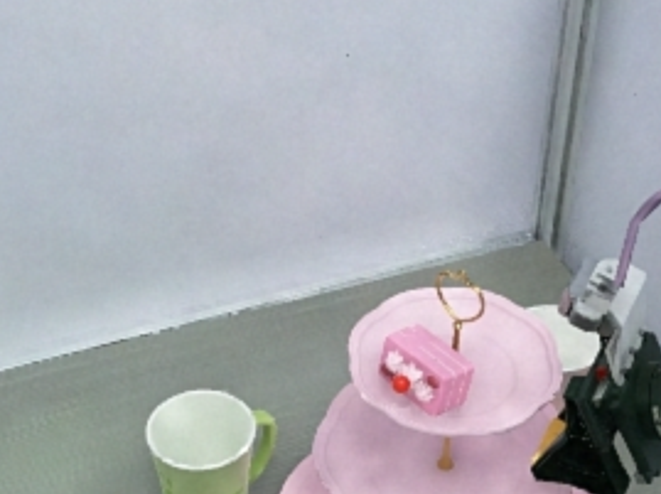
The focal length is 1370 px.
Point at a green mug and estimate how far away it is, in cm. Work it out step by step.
Pixel: (210, 438)
Edge pixels: (150, 447), (250, 486)
Size in the image = √((250 − 150)² + (486 − 447)²) = 107 px
Real size ≈ 8.9 cm
Distance from the camera = focal length × real size / size in the image = 1370 × 8.9 / 107 = 114.0 cm
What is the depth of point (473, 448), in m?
1.098
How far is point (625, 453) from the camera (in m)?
1.222
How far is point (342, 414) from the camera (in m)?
1.107
